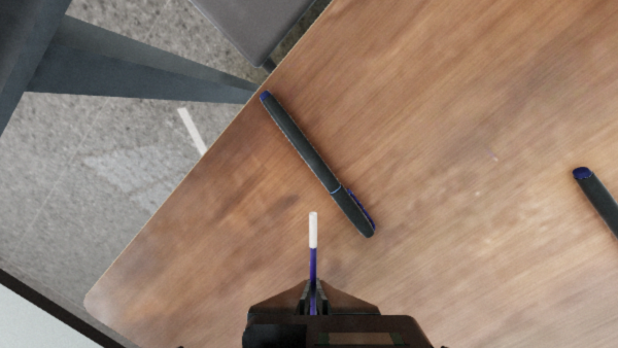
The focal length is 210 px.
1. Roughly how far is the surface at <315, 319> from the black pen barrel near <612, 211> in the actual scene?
Approx. 9.9 inches.
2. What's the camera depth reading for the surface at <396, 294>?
Approx. 8.5 inches.
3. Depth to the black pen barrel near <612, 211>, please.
Approx. 6.4 inches.
